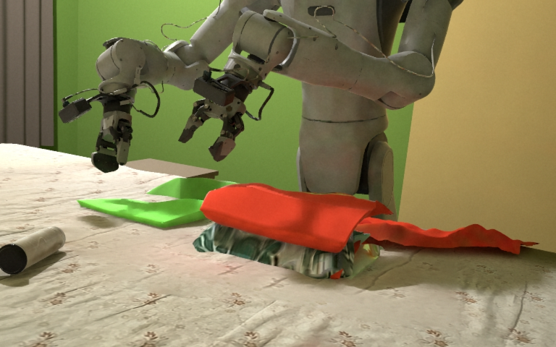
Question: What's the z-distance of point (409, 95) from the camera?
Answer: 112 cm

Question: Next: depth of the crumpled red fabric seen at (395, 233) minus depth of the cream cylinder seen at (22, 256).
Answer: 26 cm

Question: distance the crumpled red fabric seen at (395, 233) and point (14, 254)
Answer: 62 cm

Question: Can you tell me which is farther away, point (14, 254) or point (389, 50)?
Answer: Point (389, 50)

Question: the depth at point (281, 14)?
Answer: 105 cm

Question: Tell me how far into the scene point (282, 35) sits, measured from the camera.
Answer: 103 cm

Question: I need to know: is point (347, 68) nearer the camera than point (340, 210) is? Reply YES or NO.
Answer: NO

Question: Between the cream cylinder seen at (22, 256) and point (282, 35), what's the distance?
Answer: 58 cm

